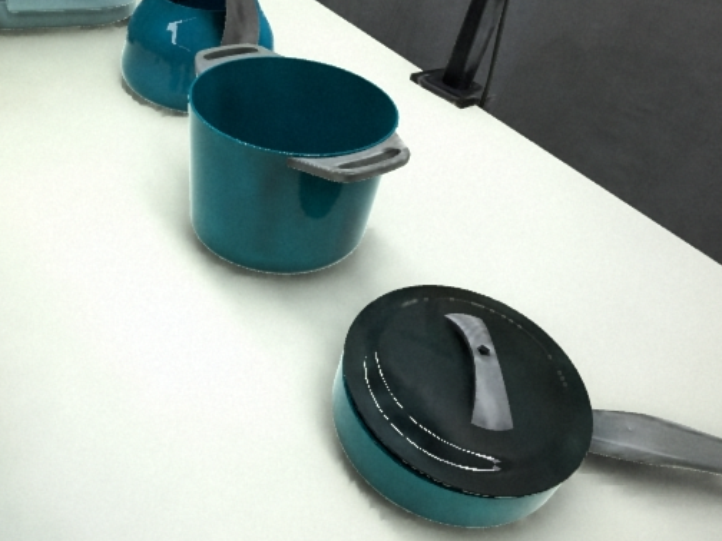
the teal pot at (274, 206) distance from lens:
304 millimeters.
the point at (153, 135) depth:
420 millimeters.
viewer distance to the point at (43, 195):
350 millimeters.
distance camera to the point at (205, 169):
308 millimeters.
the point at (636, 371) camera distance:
349 millimeters.
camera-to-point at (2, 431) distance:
242 millimeters.
